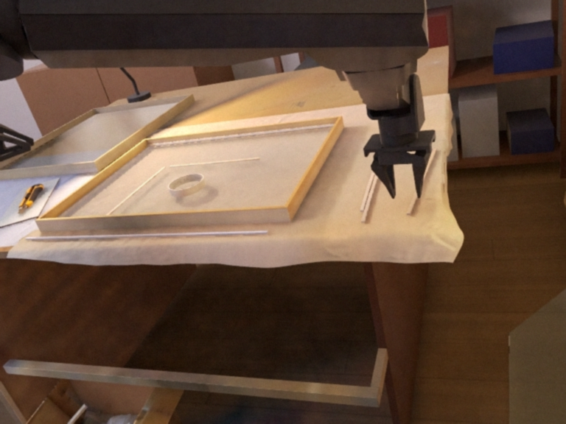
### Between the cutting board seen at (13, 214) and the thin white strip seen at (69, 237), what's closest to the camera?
the thin white strip

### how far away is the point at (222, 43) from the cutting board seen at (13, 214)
~105.6 centimetres

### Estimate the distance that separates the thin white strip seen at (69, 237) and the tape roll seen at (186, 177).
~27.7 centimetres

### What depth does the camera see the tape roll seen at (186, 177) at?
~117.9 centimetres

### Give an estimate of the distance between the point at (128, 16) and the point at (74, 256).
~72.9 centimetres

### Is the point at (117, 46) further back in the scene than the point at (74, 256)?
no

